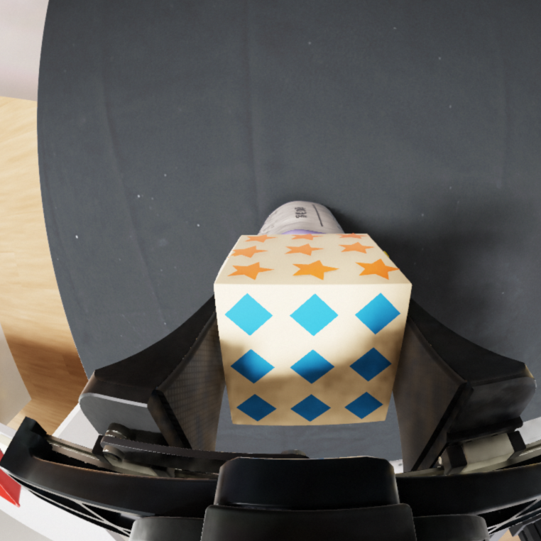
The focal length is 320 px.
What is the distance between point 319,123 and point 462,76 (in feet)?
0.427

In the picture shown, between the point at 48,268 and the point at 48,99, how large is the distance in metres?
1.205

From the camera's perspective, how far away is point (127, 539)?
598 mm

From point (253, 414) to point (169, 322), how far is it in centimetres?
20.6

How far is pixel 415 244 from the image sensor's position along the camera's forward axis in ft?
0.793

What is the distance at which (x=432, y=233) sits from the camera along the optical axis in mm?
237

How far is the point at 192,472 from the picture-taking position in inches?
2.58

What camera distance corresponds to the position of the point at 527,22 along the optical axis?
159 millimetres

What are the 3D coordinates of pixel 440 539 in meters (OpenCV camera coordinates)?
(0.020, 0.035, 0.027)

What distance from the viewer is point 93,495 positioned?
0.143ft

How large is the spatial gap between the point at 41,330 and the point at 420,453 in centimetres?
171.0

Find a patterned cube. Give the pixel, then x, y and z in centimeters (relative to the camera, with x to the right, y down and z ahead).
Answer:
(321, 306), at (1.4, 1.0, 8.7)

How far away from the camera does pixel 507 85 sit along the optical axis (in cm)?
18.6

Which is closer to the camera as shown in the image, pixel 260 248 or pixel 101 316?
pixel 260 248

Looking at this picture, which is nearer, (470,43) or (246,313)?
(246,313)

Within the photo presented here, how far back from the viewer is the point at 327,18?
0.630ft

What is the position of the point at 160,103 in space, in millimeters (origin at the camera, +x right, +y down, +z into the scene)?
(-94, -135, 228)

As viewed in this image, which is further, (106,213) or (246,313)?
(106,213)
